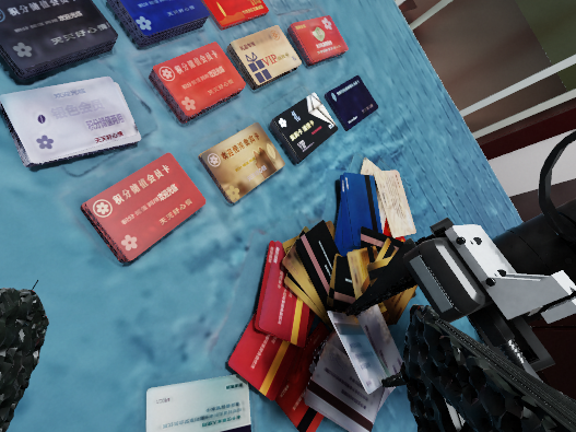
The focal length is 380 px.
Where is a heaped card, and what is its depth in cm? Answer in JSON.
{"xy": [275, 310], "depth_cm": 34.0}
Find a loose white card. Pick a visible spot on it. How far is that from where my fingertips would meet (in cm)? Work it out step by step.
Where the fingertips would meet: pixel (225, 317), depth: about 9.8 cm
Loose white card: pixel (208, 430), depth: about 28.9 cm
Forward = object depth - fingertip depth = 28.9 - 9.8 = 19.1 cm
Right of the fingertips: about -2.4 cm
Down from the fingertips: about 14.3 cm
Distance = sqrt(forward^2 + right^2 + down^2) = sqrt(19.1^2 + (-2.4)^2 + 14.3^2) = 24.0 cm
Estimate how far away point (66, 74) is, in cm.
31.2
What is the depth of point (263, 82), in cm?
41.8
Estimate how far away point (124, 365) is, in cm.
27.3
